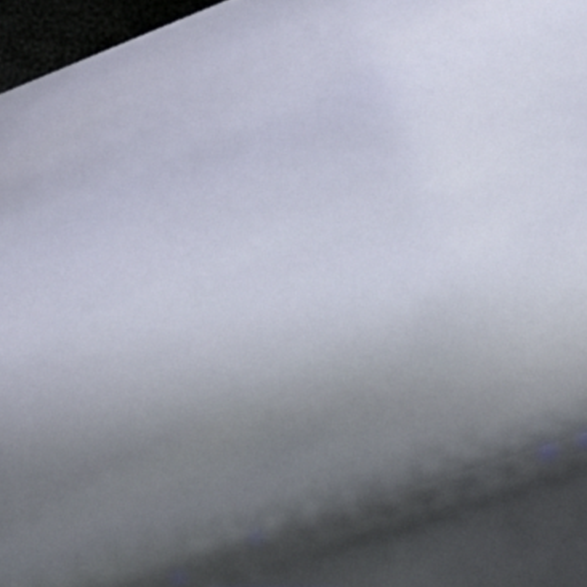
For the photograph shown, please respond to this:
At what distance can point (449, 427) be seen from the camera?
0.040 metres

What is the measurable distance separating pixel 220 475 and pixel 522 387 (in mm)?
14

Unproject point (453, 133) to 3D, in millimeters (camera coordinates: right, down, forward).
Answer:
(12, -12, 72)

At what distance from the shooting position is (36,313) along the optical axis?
0.073 m

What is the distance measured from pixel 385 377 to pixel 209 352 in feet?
0.045

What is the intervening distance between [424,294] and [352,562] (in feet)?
0.056

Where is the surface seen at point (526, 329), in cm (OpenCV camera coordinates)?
(1.1, 0.2, 4.5)

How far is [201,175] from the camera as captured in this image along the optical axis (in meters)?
0.088

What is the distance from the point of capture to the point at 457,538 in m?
0.039

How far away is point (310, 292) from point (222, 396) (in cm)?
1.0

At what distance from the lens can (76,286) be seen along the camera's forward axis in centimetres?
7.5

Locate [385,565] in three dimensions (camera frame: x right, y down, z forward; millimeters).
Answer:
(4, 12, 40)

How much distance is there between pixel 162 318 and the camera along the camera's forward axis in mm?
63

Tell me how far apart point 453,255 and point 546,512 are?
0.064 feet

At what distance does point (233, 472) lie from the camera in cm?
4.4

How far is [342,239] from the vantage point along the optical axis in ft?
0.205

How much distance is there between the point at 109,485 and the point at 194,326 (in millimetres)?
15

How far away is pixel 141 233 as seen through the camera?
0.080 meters
